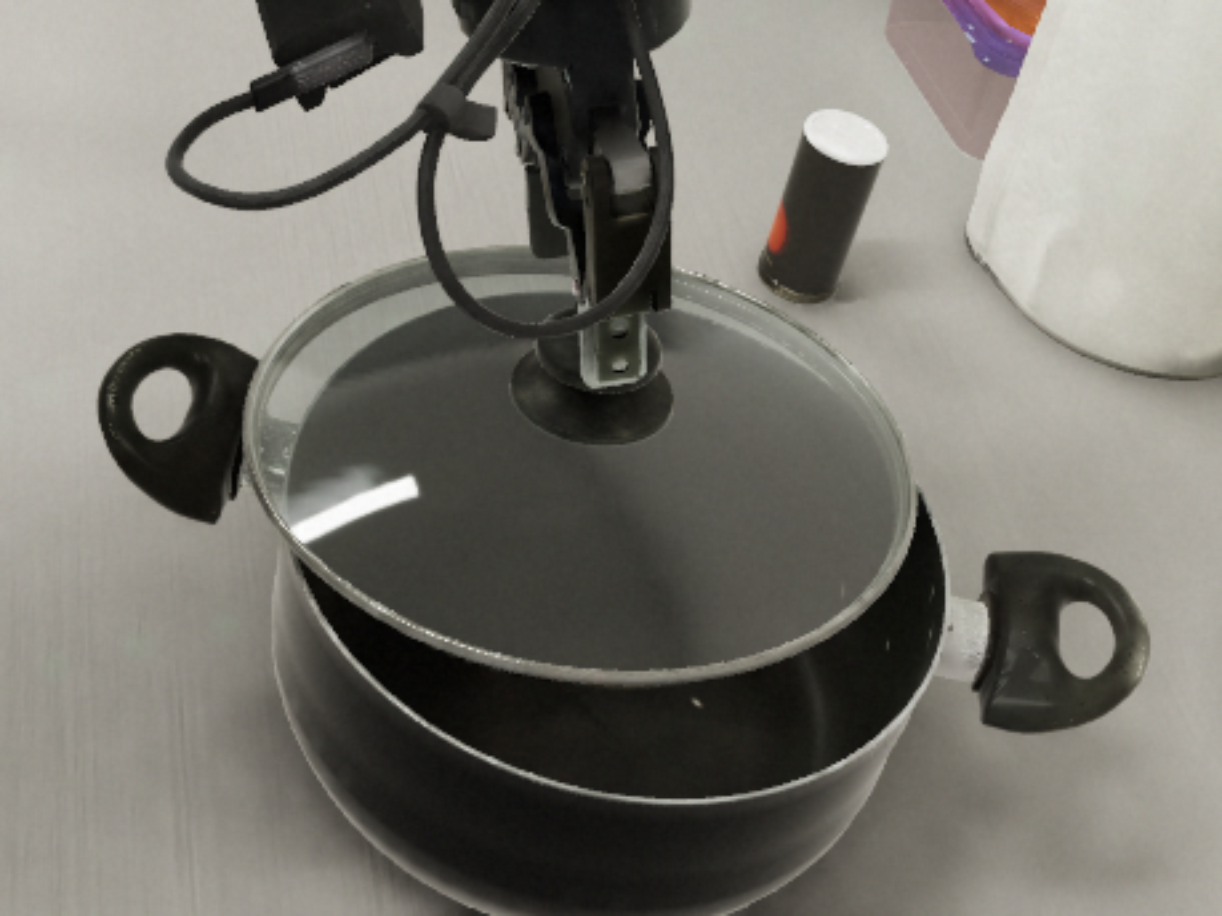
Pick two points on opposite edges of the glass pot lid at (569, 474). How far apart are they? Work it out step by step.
Actual span ≈ 23.9 cm
Edges: (245, 461), (915, 489)
Apparent span = √((915 - 245)² + (489 - 461)²) = 671 px
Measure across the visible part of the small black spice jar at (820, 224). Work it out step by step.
Actual span ≈ 3.9 cm
Edges: (777, 209), (854, 237)
Apparent span = √((854 - 777)² + (237 - 209)²) = 82 px
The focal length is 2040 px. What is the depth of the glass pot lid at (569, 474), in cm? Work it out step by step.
Distance = focal length × actual span / apparent span = 2040 × 23.9 / 671 = 72.7 cm
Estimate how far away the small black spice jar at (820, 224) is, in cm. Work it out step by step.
Distance = focal length × actual span / apparent span = 2040 × 3.9 / 82 = 97.0 cm
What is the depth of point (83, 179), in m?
0.977
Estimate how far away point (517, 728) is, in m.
0.773
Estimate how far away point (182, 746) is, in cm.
74.4
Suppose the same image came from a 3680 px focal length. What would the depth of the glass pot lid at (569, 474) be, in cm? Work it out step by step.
Distance = focal length × actual span / apparent span = 3680 × 23.9 / 671 = 131.1 cm
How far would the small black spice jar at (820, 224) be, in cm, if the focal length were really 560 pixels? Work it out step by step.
Distance = focal length × actual span / apparent span = 560 × 3.9 / 82 = 26.6 cm
